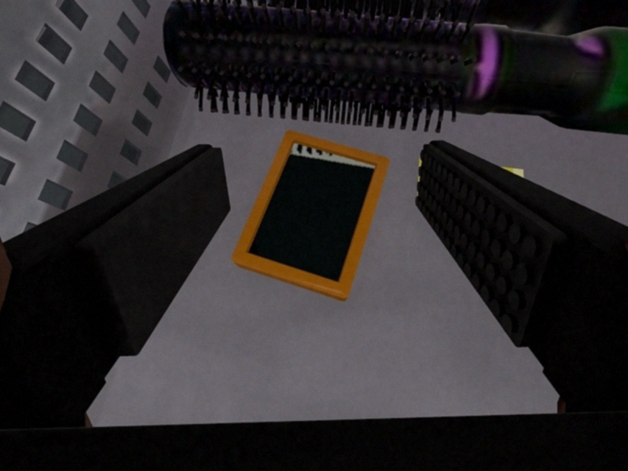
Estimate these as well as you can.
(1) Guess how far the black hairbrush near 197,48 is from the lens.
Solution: Around 113 mm.
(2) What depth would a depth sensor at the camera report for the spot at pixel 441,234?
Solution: About 83 mm from the camera.
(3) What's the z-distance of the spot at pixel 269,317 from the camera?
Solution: 112 mm or so.
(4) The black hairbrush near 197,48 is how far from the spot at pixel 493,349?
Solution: roughly 138 mm
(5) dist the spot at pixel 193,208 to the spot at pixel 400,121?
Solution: 94 mm or so.
